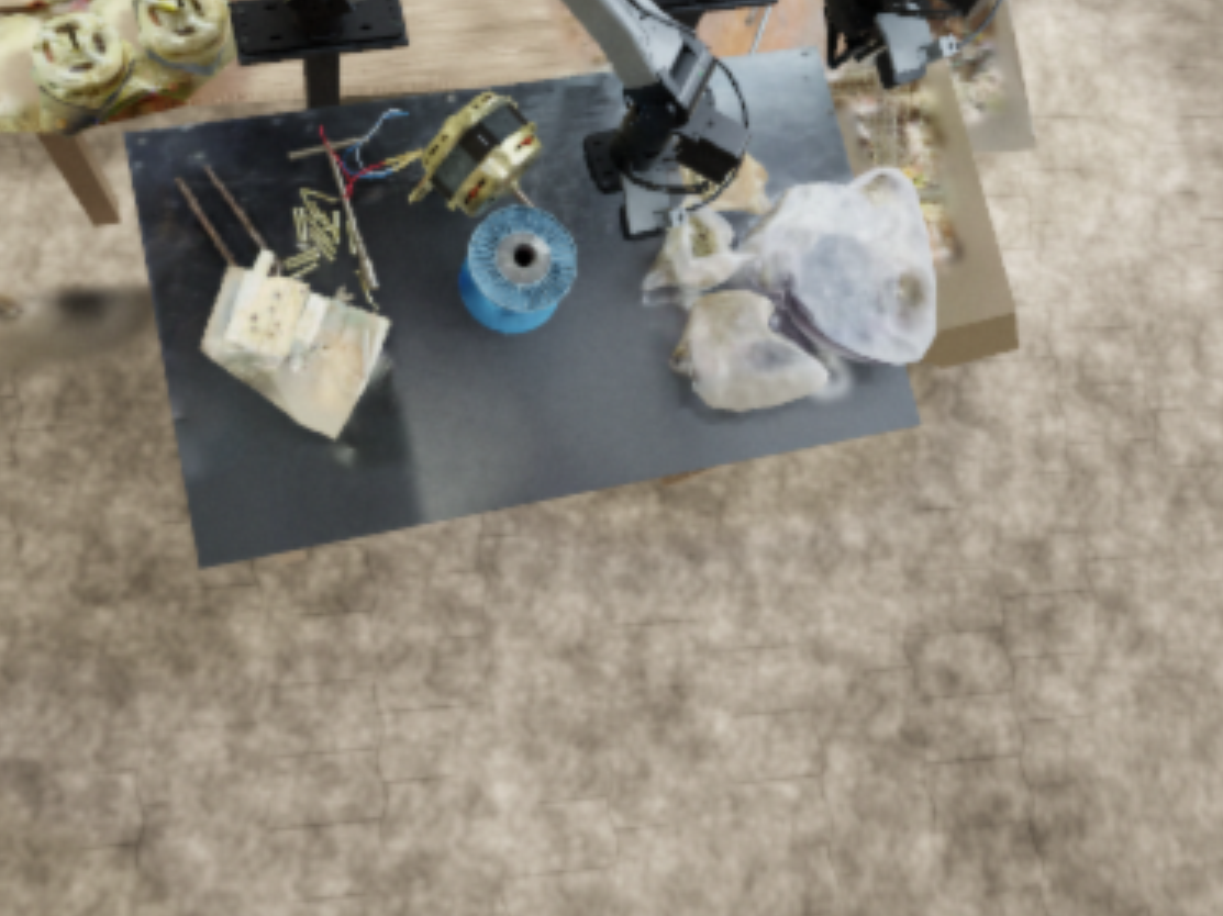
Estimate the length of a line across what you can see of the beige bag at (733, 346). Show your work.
Physical size ≈ 16.2 cm
Endpoints: (695, 299), (779, 404)
Size in pixels = √((779 − 695)² + (404 − 299)²) = 134 px
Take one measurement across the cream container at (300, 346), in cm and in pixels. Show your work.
Physical size ≈ 19.3 cm
Endpoints: (218, 299), (365, 383)
Size in pixels = √((365 − 218)² + (383 − 299)²) = 169 px
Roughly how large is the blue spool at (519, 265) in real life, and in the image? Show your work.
Physical size ≈ 15.2 cm
Endpoints: (498, 332), (538, 211)
Size in pixels = √((538 − 498)² + (332 − 211)²) = 127 px
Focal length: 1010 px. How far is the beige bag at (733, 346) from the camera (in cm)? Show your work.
Depth = focal length × physical size / size in pixels = 1010 × 16.2 / 134 = 122.1 cm
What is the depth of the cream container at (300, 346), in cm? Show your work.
Depth = focal length × physical size / size in pixels = 1010 × 19.3 / 169 = 115.3 cm
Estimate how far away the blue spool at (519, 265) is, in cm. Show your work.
Depth = focal length × physical size / size in pixels = 1010 × 15.2 / 127 = 120.9 cm
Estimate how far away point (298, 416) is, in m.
1.12
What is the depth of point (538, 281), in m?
1.14
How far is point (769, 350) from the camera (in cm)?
120.8
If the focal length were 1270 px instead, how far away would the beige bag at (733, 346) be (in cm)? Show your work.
Depth = focal length × physical size / size in pixels = 1270 × 16.2 / 134 = 153.5 cm
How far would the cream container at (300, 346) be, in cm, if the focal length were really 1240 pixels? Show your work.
Depth = focal length × physical size / size in pixels = 1240 × 19.3 / 169 = 141.6 cm
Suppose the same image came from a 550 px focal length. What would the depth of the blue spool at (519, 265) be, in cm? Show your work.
Depth = focal length × physical size / size in pixels = 550 × 15.2 / 127 = 65.8 cm
